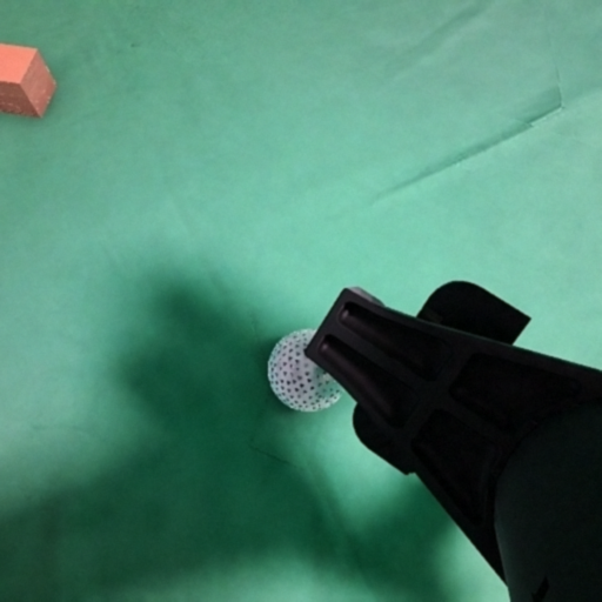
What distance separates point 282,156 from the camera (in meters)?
0.326

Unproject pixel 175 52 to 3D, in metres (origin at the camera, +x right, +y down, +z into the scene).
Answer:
(-0.089, -0.176, 0.361)

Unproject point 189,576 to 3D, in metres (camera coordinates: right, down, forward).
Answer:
(-0.051, 0.126, 0.232)

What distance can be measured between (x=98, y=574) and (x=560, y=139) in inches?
14.26

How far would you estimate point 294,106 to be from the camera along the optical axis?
34.2 cm

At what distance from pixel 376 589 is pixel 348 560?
17 millimetres

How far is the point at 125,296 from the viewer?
11.27 inches

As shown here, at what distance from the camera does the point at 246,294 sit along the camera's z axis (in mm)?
287

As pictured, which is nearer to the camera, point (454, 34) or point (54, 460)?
point (54, 460)

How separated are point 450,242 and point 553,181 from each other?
82 mm

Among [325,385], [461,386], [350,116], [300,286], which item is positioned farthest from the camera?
[350,116]

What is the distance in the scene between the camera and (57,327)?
279 mm

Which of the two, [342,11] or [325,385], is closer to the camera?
[325,385]

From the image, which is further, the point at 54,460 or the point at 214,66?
the point at 214,66

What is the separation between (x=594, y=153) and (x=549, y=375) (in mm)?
274

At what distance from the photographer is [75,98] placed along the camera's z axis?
343 mm

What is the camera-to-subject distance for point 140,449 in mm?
254

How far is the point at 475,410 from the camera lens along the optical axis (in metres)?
0.119

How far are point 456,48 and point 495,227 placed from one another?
147mm

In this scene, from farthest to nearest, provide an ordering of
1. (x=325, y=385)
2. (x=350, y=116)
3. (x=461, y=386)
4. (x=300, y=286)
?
(x=350, y=116)
(x=300, y=286)
(x=325, y=385)
(x=461, y=386)

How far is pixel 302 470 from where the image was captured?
25.1cm

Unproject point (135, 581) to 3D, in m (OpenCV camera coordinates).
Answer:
(-0.075, 0.127, 0.231)

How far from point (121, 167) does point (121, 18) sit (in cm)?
13.5
